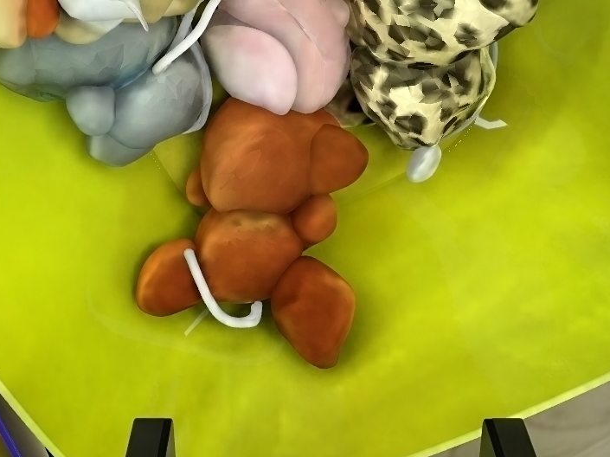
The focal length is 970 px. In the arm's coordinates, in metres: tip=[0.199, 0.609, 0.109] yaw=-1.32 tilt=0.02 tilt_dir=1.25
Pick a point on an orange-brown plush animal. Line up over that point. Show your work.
Orange-brown plush animal: pixel (261, 216)
Where the gripper would land: (317, 222)
Gap right in the picture: about -0.016 m
Gap up in the picture: about 0.000 m
Picture right, in the arm's axes = (cos(yaw), sin(yaw)) = (cos(-1.32), sin(-1.32)) = (0.248, -0.969)
Picture up, in the arm's axes = (-sin(yaw), cos(yaw)) = (0.969, 0.248)
Move = gap right * picture right + gap up * picture up = -0.016 * (0.248, -0.969) + 0.000 * (0.969, 0.248) = (-0.004, 0.016) m
Goal = tip + move = (0.199, 0.609) + (-0.004, 0.016) = (0.195, 0.625) m
Length of the move = sqrt((-0.004)^2 + 0.016^2) = 0.016 m
Already lined up (within 0.02 m)? 0.016 < 0.02, so yes
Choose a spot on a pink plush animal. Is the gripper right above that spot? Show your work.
Pink plush animal: pixel (279, 67)
Where the gripper would land: (317, 222)
Gap right in the picture: about -0.011 m
Gap up in the picture: about 0.044 m
Picture right, in the arm's axes = (cos(yaw), sin(yaw)) = (cos(-1.32), sin(-1.32)) = (0.248, -0.969)
Picture up, in the arm's axes = (-sin(yaw), cos(yaw)) = (0.969, 0.248)
Move = gap right * picture right + gap up * picture up = -0.011 * (0.248, -0.969) + 0.044 * (0.969, 0.248) = (0.040, 0.022) m
Goal = tip + move = (0.199, 0.609) + (0.040, 0.022) = (0.239, 0.631) m
Length of the move = sqrt(0.040^2 + 0.022^2) = 0.046 m
Lined up (within 0.02 m)? 0.046 >= 0.02, so no
